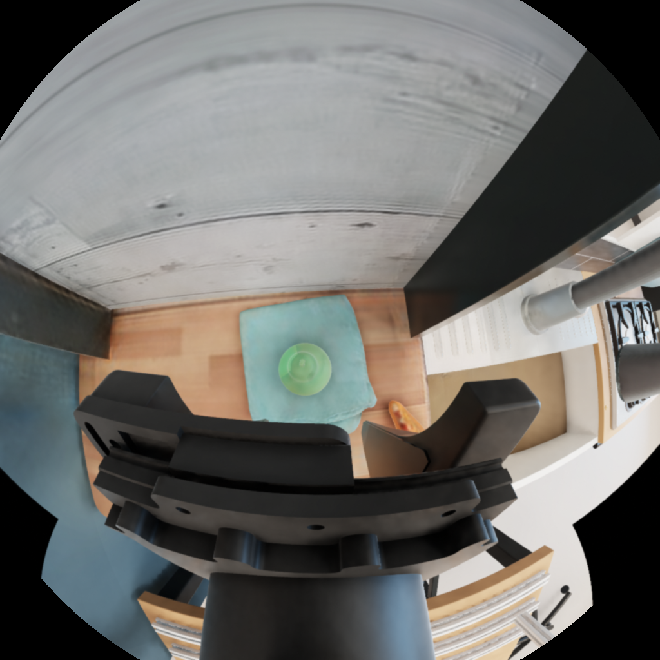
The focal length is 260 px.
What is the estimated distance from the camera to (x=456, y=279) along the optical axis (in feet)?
0.489

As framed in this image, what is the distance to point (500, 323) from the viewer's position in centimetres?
24.5

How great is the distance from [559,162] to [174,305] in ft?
0.987

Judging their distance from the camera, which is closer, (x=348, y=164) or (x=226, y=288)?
(x=348, y=164)

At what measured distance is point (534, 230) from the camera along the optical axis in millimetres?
78

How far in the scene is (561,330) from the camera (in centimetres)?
24.9

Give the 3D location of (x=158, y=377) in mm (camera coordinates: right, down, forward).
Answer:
(-38, 11, 49)

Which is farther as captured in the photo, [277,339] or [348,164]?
[277,339]

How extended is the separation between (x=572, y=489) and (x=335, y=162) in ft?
4.896

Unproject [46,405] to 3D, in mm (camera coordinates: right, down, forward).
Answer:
(-307, 82, 155)

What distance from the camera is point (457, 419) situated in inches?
2.20

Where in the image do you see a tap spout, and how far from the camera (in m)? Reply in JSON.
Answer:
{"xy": [608, 282], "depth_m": 0.131}

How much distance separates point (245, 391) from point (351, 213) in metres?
0.171

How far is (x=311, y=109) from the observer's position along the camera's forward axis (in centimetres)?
6.6

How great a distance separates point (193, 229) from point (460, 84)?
0.143 metres

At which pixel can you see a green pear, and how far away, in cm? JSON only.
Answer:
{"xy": [296, 368], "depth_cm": 16.9}

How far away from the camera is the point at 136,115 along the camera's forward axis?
0.164ft

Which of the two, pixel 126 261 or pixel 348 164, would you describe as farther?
pixel 126 261

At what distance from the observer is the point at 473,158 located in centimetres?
8.5
